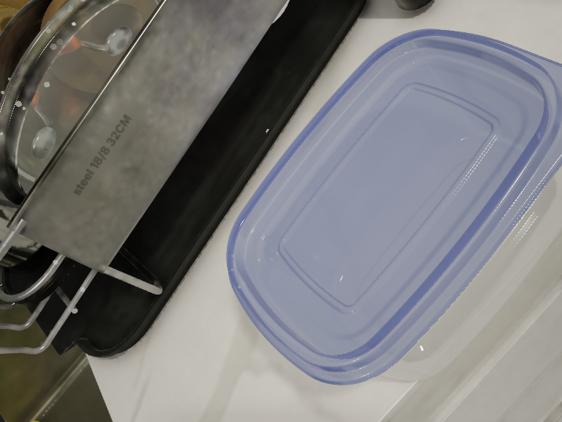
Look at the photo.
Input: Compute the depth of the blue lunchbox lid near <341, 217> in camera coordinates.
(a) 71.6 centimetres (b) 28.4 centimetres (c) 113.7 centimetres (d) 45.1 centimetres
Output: (b) 28.4 centimetres
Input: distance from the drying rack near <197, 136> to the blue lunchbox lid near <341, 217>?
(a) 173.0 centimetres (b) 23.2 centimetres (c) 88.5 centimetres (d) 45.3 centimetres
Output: (b) 23.2 centimetres
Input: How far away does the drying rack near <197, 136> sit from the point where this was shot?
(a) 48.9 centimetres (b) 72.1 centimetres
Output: (a) 48.9 centimetres
